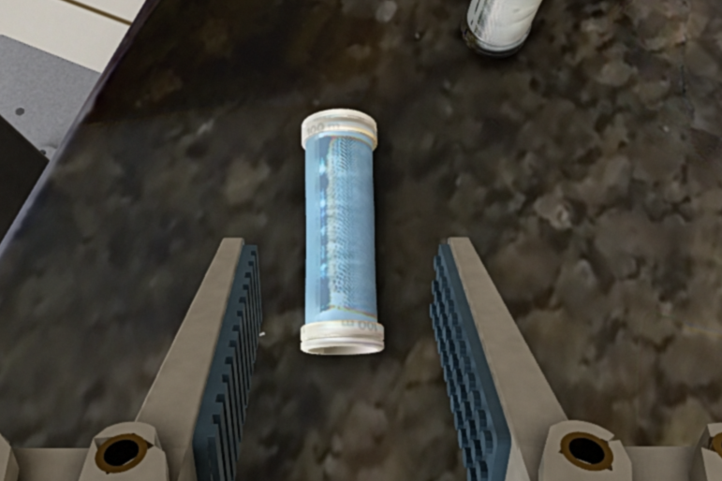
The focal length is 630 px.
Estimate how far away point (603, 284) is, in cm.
17.1
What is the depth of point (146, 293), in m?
0.170
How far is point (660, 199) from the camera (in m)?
0.178
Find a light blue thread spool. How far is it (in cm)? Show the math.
Pixel: (341, 304)
Edges: (342, 108), (342, 354)
Span in pixels = 354 - 108 = 246 px
True span ≈ 6.3 cm
Depth = focal length · true span / span in pixels = 630 · 6.3 / 246 = 16.1 cm
